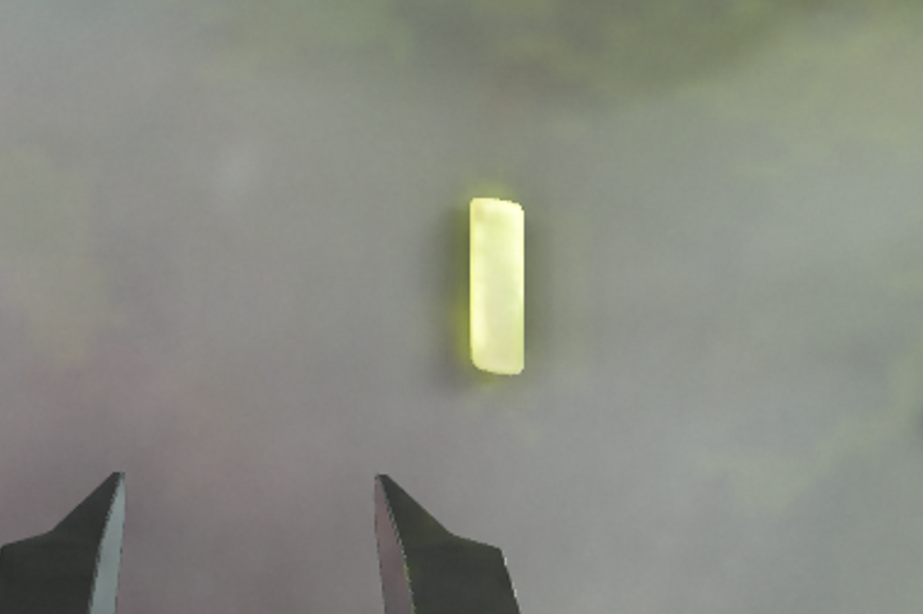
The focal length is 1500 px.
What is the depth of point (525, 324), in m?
0.261
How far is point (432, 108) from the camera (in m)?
0.253
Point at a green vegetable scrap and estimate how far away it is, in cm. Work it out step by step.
Pixel: (505, 307)
Edges: (497, 201), (497, 371)
Apparent size = 371 - 201 = 170 px
Real size: about 2.9 cm
Depth = focal length * real size / apparent size = 1500 * 2.9 / 170 = 25.6 cm
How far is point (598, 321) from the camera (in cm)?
26.2
